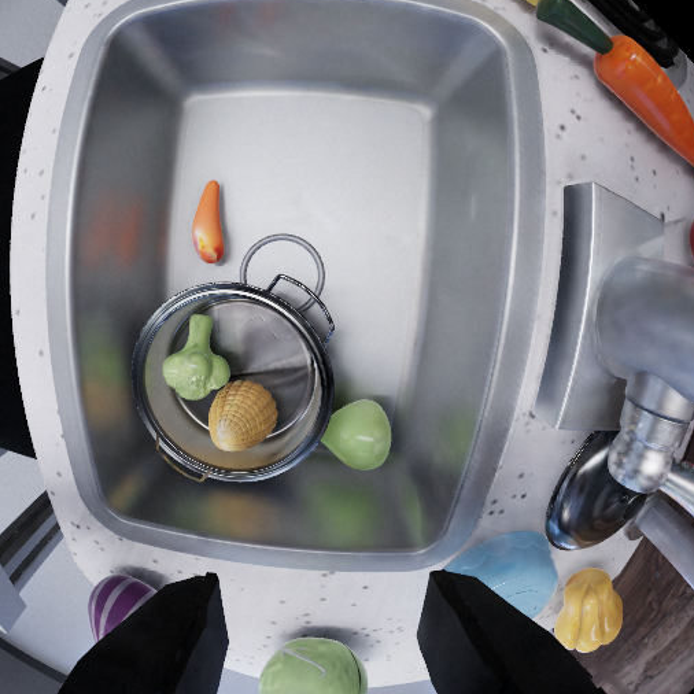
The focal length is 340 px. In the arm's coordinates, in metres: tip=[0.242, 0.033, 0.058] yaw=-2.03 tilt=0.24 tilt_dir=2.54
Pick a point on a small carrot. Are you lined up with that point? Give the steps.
Small carrot: pixel (210, 240)
Spot straight below the gripper: (323, 427)
Gap right in the image ≈ -0.055 m
Gap up in the image ≈ 0.095 m
Image right, in the arm's axes = (cos(yaw), sin(yaw)) = (cos(-2.03), sin(-2.03)) = (-0.443, -0.896)
Image up, in the arm's axes = (-sin(yaw), cos(yaw)) = (0.896, -0.443)
Move = gap right × image right + gap up × image up = -0.055 × (-0.443, -0.896) + 0.095 × (0.896, -0.443) = (0.109, 0.007) m
Goal = tip + move = (0.242, 0.033) + (0.109, 0.007) = (0.351, 0.040) m
Distance to move = √(0.109² + 0.007²) = 0.109 m
Lined up (within 0.02 m)? 0.109 ≥ 0.02, so no
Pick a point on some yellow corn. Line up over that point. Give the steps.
Yellow corn: pixel (240, 414)
Spot straight below the gripper: (323, 427)
Gap right in the image ≈ -0.038 m
Gap up in the image ≈ 0.014 m
Image right, in the arm's axes = (cos(yaw), sin(yaw)) = (cos(-2.03), sin(-2.03)) = (-0.443, -0.896)
Image up, in the arm's axes = (-sin(yaw), cos(yaw)) = (0.896, -0.443)
Move = gap right × image right + gap up × image up = -0.038 × (-0.443, -0.896) + 0.014 × (0.896, -0.443) = (0.029, 0.028) m
Goal = tip + move = (0.242, 0.033) + (0.029, 0.028) = (0.271, 0.061) m
Distance to move = √(0.029² + 0.028²) = 0.040 m
Lined up before the move (within 0.02 m)? 0.040 ≥ 0.02, so no
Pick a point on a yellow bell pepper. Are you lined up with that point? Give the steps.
Yellow bell pepper: pixel (576, 628)
Spot straight below the gripper: (323, 427)
Gap right in the image ≈ 0.165 m
Gap up in the image ≈ -0.110 m
Image right, in the arm's axes = (cos(yaw), sin(yaw)) = (cos(-2.03), sin(-2.03)) = (-0.443, -0.896)
Image up, in the arm's axes = (-sin(yaw), cos(yaw)) = (0.896, -0.443)
Move = gap right × image right + gap up × image up = 0.165 × (-0.443, -0.896) + (-0.110) × (0.896, -0.443) = (-0.172, -0.099) m
Goal = tip + move = (0.242, 0.033) + (-0.172, -0.099) = (0.070, -0.066) m
Distance to move = √((-0.172)² + (-0.099)²) = 0.198 m
Lined up (within 0.02 m)? 0.198 ≥ 0.02, so no
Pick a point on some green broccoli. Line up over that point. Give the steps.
Green broccoli: pixel (195, 373)
Spot straight below the gripper: (323, 427)
Gap right in the image ≈ -0.058 m
Gap up in the image ≈ 0.035 m
Image right, in the arm's axes = (cos(yaw), sin(yaw)) = (cos(-2.03), sin(-2.03)) = (-0.443, -0.896)
Image up, in the arm's axes = (-sin(yaw), cos(yaw)) = (0.896, -0.443)
Move = gap right × image right + gap up × image up = -0.058 × (-0.443, -0.896) + 0.035 × (0.896, -0.443) = (0.057, 0.036) m
Goal = tip + move = (0.242, 0.033) + (0.057, 0.036) = (0.299, 0.069) m
Distance to move = √(0.057² + 0.036²) = 0.067 m
Lined up before the move (within 0.02 m)? 0.067 ≥ 0.02, so no
